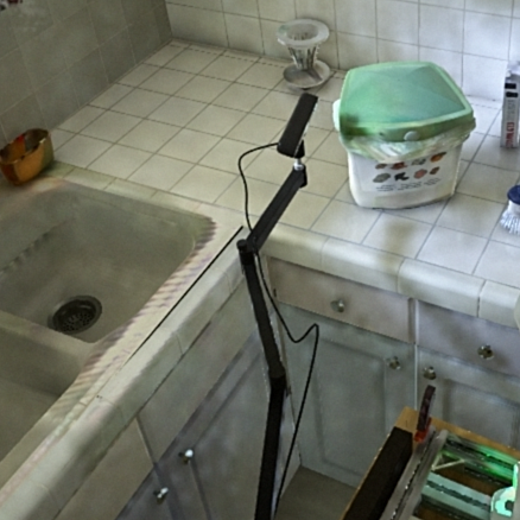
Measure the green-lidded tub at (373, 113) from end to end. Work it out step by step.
Actual span: about 29.5 cm
Edges: (393, 62), (422, 206)
Apparent span = sqrt((422 - 393)^2 + (206 - 62)^2) = 147 px
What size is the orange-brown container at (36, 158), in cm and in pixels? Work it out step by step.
Actual span: about 12.5 cm
Edges: (2, 174), (51, 139)
Apparent span = sqrt((51 - 2)^2 + (174 - 139)^2) = 60 px
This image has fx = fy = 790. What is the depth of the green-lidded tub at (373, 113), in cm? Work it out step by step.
Distance = focal length * actual span / apparent span = 790 * 29.5 / 147 = 158.5 cm
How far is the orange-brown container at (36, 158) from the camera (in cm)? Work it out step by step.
Distance = focal length * actual span / apparent span = 790 * 12.5 / 60 = 164.6 cm
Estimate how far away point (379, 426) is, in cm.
178.1
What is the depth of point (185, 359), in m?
1.401
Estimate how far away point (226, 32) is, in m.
2.130
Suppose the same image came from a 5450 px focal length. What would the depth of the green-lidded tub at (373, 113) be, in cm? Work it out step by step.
Distance = focal length * actual span / apparent span = 5450 * 29.5 / 147 = 1093.7 cm
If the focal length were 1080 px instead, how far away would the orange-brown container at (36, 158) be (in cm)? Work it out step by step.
Distance = focal length * actual span / apparent span = 1080 * 12.5 / 60 = 225.0 cm
